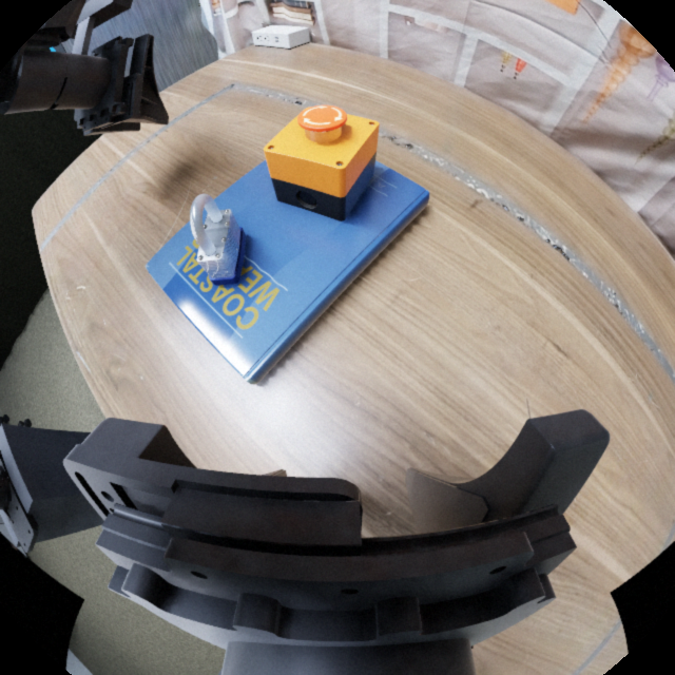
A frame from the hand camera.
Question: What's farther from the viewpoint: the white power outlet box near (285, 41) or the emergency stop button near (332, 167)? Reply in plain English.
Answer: Of the pair the white power outlet box near (285, 41) and the emergency stop button near (332, 167), the one farther out is the white power outlet box.

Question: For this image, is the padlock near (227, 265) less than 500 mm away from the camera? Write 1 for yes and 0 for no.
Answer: 1

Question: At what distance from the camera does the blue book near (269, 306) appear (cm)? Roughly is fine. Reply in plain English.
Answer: Looking through the camera, the blue book near (269, 306) is about 23 cm away.

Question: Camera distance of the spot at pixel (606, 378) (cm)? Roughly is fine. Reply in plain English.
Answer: Along the camera's viewing axis, the spot at pixel (606, 378) is 22 cm out.

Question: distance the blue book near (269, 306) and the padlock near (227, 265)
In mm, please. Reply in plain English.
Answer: The actual distance between the blue book near (269, 306) and the padlock near (227, 265) is close to 46 mm.

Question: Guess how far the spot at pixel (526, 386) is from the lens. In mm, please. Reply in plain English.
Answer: The distance between the lens and the spot at pixel (526, 386) is 226 mm.

